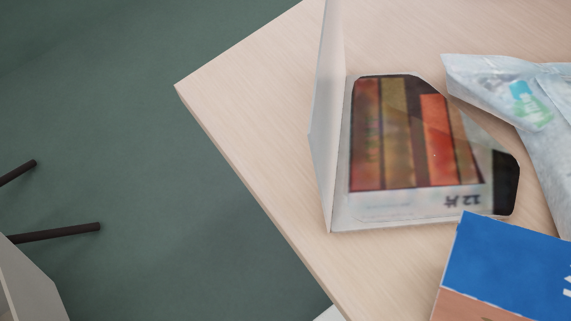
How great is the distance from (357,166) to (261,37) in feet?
0.630

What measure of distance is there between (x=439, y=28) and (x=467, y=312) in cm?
30.4

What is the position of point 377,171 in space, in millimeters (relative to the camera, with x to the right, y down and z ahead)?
(75, 9, 413)

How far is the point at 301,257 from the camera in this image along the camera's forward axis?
1.314 ft

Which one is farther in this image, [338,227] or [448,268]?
[338,227]

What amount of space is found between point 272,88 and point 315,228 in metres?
0.154

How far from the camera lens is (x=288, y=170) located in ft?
1.427

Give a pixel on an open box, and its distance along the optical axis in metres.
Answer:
[402, 137], 0.427 metres

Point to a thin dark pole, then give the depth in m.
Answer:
(44, 235), 1.234 m

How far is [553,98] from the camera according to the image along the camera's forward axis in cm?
38.8

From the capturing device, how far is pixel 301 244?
39.7cm

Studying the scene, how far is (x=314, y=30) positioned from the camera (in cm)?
52.1

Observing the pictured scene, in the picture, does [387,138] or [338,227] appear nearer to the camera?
[338,227]

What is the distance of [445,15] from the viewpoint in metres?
0.504

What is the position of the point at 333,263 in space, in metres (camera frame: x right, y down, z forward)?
(0.036, 0.078, 0.384)

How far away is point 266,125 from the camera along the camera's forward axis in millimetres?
465

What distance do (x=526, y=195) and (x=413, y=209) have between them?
87mm

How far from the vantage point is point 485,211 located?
1.248ft
